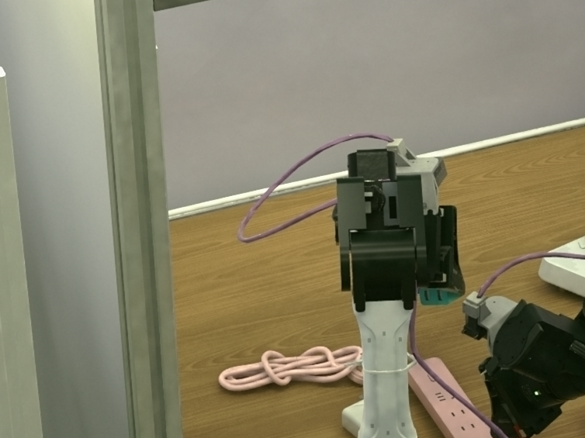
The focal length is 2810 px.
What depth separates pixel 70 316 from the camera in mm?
2951

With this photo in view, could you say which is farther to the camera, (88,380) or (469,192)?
(469,192)

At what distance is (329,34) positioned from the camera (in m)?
3.67

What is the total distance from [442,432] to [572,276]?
316 millimetres

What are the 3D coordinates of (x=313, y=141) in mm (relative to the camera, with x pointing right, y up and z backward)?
(28, 104, -3758)

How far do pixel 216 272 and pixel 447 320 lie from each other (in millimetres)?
314

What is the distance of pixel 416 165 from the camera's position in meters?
3.35

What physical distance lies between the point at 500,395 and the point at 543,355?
0.14 meters

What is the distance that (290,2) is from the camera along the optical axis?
3.62m

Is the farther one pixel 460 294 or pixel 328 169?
pixel 328 169

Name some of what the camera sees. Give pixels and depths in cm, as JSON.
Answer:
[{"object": "pink cord", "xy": [280, 374], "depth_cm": 340.7}]

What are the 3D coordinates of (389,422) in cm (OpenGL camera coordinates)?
(10.4, -21.8, -300.1)

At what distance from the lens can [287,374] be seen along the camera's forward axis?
3.41 meters

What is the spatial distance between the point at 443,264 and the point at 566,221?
1.294 ft

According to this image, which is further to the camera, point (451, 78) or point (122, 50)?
point (451, 78)

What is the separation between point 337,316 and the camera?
3.53 metres

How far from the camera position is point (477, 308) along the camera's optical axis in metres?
3.11

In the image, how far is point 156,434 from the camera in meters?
2.54
